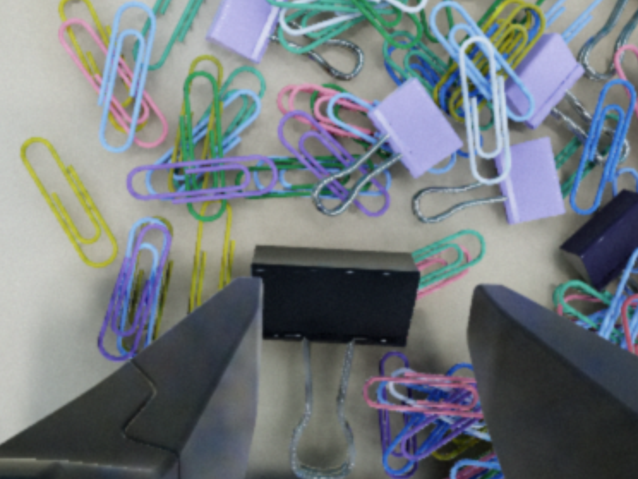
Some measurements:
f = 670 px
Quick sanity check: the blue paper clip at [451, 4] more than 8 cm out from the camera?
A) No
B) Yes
B) Yes
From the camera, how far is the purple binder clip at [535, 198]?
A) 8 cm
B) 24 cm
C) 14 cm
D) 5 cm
C) 14 cm
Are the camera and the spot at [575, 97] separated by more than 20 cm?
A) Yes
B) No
B) No
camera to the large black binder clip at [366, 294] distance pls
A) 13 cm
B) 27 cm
A) 13 cm
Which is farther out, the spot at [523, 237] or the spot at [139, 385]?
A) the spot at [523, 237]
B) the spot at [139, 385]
A) the spot at [523, 237]
